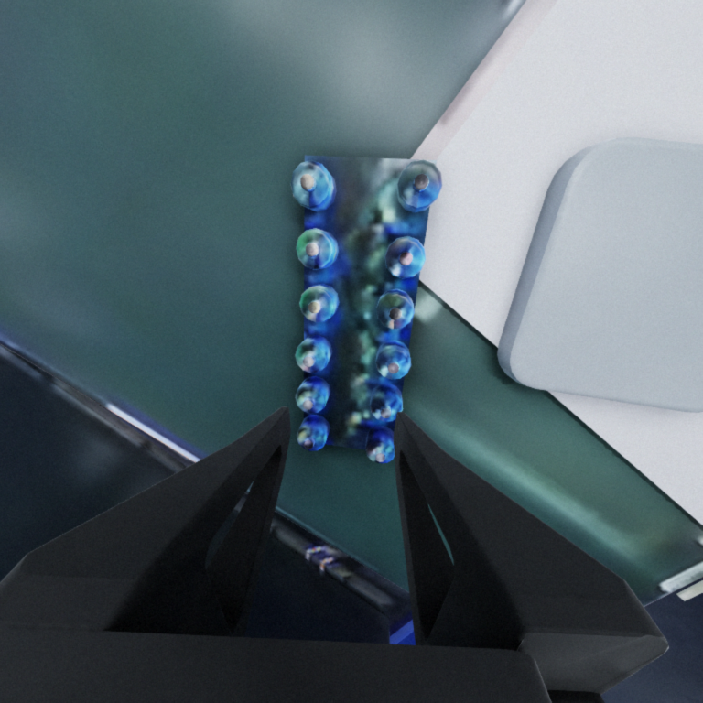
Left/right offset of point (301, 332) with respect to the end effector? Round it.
Around 3 cm left.

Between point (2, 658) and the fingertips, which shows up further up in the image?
The fingertips are further up in the image.

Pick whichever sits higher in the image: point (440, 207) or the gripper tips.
In the image, point (440, 207) appears higher than the gripper tips.

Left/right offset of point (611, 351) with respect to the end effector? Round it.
Around 13 cm right.

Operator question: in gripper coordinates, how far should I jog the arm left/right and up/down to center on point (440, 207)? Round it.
Shift 5 cm right and 8 cm up.

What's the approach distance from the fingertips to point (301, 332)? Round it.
Roughly 7 cm ahead of the tips.

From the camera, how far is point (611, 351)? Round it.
Close to 14 cm.

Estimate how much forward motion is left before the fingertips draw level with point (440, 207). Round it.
Point (440, 207) is 7 cm ahead.

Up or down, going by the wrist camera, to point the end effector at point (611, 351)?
Up, in the camera frame.

